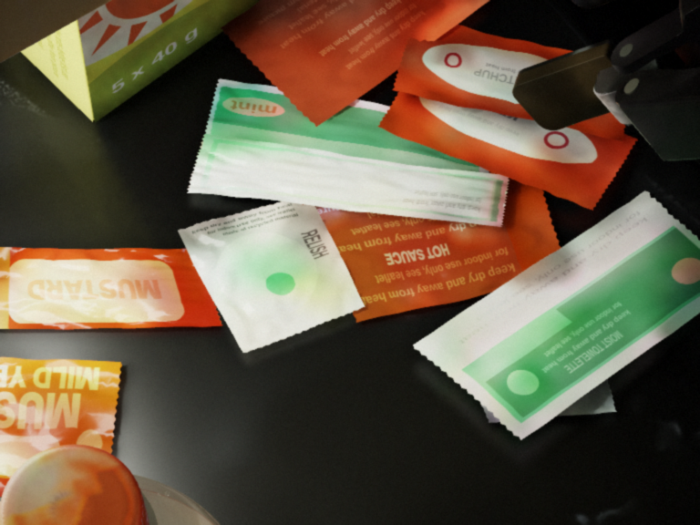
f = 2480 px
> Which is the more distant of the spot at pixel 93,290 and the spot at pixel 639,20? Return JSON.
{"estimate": "spot at pixel 639,20"}
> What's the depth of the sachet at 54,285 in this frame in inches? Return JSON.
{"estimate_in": 29.6}
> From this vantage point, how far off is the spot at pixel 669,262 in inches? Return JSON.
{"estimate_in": 29.8}
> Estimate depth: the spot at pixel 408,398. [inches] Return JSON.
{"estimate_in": 29.1}
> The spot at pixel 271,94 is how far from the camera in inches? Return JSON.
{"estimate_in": 30.9}
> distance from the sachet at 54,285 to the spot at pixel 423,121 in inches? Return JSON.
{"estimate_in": 5.0}
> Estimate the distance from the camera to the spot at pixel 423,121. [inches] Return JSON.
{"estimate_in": 30.5}
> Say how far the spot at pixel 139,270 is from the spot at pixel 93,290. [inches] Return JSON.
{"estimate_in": 0.6}
